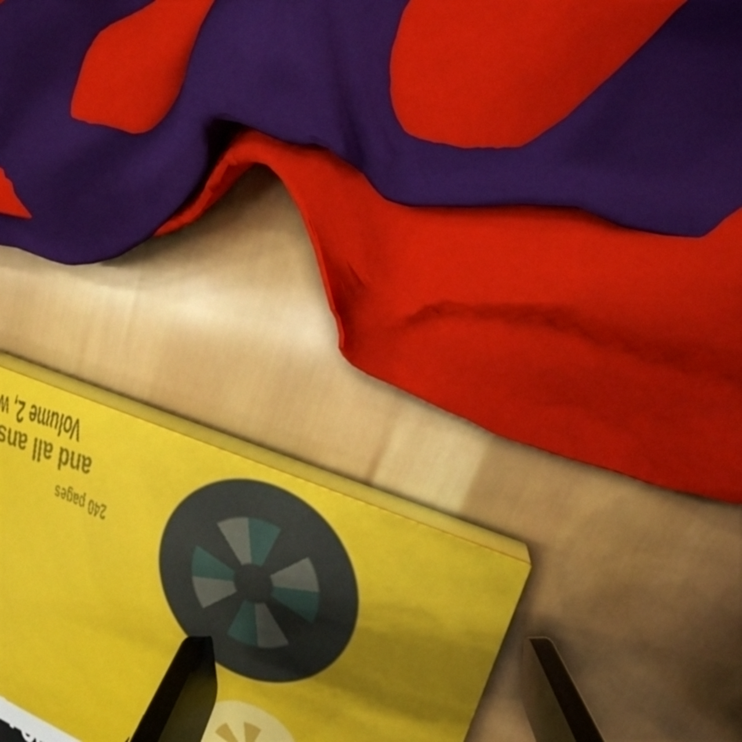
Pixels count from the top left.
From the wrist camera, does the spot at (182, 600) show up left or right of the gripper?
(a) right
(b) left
b
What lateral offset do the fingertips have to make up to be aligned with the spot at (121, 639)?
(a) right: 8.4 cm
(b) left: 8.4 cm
b
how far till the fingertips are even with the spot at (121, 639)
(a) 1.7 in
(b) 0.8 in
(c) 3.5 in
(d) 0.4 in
d
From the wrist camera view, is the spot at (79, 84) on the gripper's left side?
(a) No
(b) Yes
b
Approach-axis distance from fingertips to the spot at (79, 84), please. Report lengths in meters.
0.005 m.
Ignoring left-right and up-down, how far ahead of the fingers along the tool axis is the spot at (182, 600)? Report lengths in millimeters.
6 mm.
